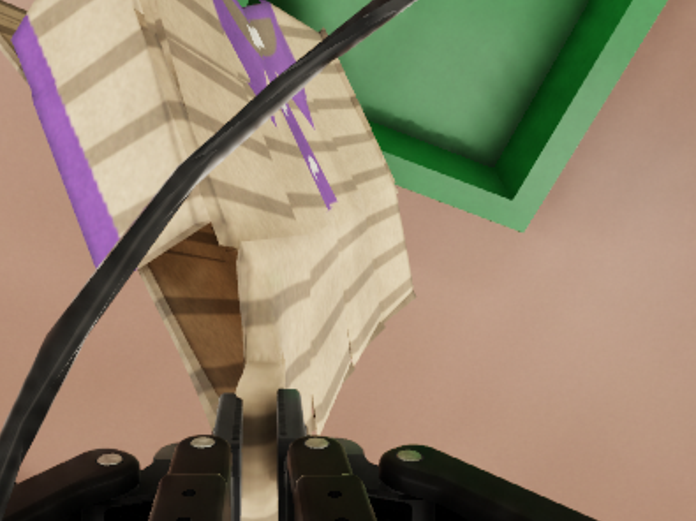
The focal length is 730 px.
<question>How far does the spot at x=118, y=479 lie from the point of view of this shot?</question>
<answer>0.141 m.</answer>
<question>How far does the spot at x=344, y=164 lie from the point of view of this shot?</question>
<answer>0.441 m.</answer>
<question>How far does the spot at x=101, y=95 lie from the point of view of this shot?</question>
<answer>0.236 m.</answer>
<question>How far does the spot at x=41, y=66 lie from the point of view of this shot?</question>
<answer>0.251 m.</answer>
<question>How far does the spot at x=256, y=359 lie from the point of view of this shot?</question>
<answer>0.203 m.</answer>
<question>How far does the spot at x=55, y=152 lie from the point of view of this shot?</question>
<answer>0.249 m.</answer>
